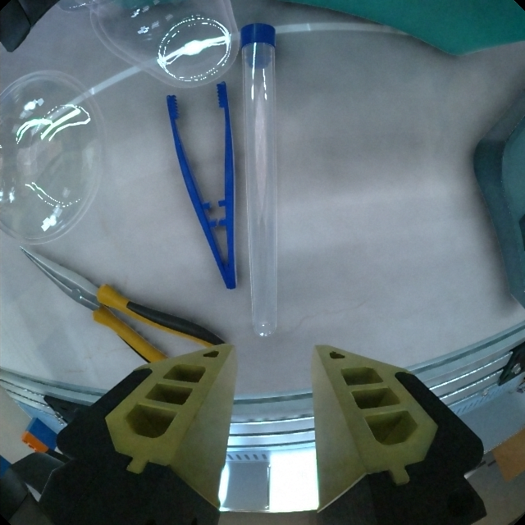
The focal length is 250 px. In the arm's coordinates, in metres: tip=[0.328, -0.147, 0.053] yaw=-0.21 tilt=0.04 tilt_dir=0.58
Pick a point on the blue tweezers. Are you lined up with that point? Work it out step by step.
Blue tweezers: at (227, 269)
Going straight down, the gripper lands at: (273, 303)
Gap right in the image ≈ -0.022 m
Gap up in the image ≈ 0.018 m
Image right, in the arm's axes = (cos(yaw), sin(yaw)) = (cos(-0.21), sin(-0.21)) = (0.978, -0.208)
Image up, in the arm's axes = (-sin(yaw), cos(yaw)) = (0.208, 0.978)
Move = gap right × image right + gap up × image up = -0.022 × (0.978, -0.208) + 0.018 × (0.208, 0.978) = (-0.018, 0.022) m
New position = tip + move = (0.328, -0.147) + (-0.018, 0.022) = (0.310, -0.125) m
Length of the move = √((-0.018)² + 0.022²) = 0.028 m
Lined up (within 0.02 m)? 0.028 ≥ 0.02, so no
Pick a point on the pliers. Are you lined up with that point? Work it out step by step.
Pliers: at (66, 280)
Going straight down, the gripper lands at: (273, 303)
Gap right in the image ≈ -0.129 m
Gap up in the image ≈ 0.012 m
Image right, in the arm's axes = (cos(yaw), sin(yaw)) = (cos(-0.21), sin(-0.21)) = (0.978, -0.208)
Image up, in the arm's axes = (-sin(yaw), cos(yaw)) = (0.208, 0.978)
Move = gap right × image right + gap up × image up = -0.129 × (0.978, -0.208) + 0.012 × (0.208, 0.978) = (-0.124, 0.039) m
New position = tip + move = (0.328, -0.147) + (-0.124, 0.039) = (0.204, -0.108) m
Length of the move = √((-0.124)² + 0.039²) = 0.130 m
Lined up (within 0.02 m)? 0.130 ≥ 0.02, so no
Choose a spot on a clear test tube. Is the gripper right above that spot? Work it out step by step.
Clear test tube: at (264, 93)
Going straight down, the gripper lands at: (273, 303)
Gap right in the image ≈ -0.001 m
Gap up in the image ≈ 0.098 m
Image right, in the arm's axes = (cos(yaw), sin(yaw)) = (cos(-0.21), sin(-0.21)) = (0.978, -0.208)
Image up, in the arm's axes = (-sin(yaw), cos(yaw)) = (0.208, 0.978)
Move = gap right × image right + gap up × image up = -0.001 × (0.978, -0.208) + 0.098 × (0.208, 0.978) = (0.019, 0.096) m
New position = tip + move = (0.328, -0.147) + (0.019, 0.096) = (0.347, -0.051) m
Length of the move = √(0.019² + 0.096²) = 0.098 m
Lined up (within 0.02 m)? 0.098 ≥ 0.02, so no
